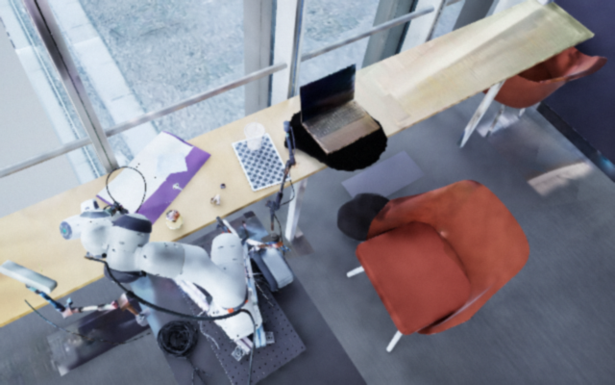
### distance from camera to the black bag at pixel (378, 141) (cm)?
237

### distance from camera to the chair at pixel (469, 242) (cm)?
236

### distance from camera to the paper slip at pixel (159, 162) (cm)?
220

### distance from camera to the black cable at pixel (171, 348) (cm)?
175

